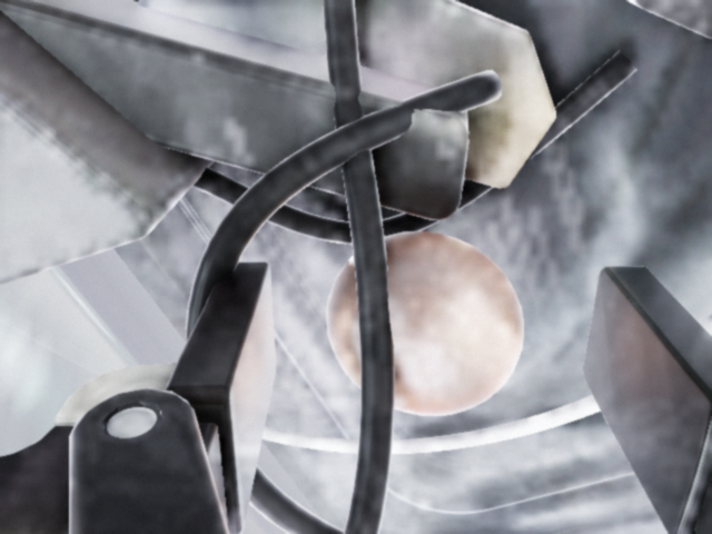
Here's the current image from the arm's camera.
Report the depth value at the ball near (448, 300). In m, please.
0.098 m
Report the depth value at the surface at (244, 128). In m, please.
0.109 m
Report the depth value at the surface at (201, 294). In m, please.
0.096 m
